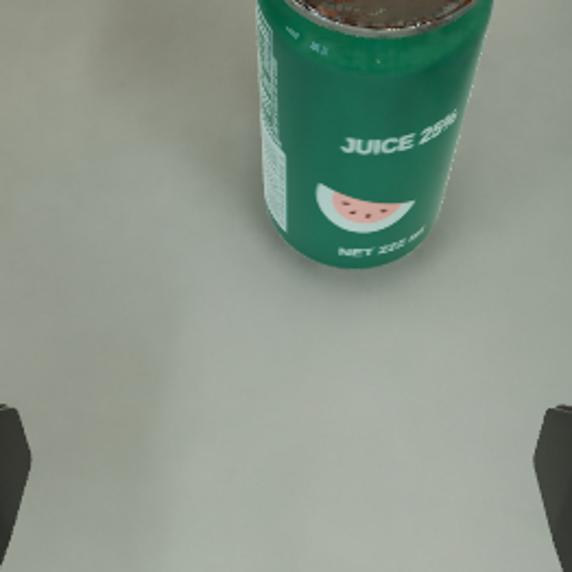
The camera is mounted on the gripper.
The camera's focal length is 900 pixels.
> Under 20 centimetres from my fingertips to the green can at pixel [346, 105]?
yes
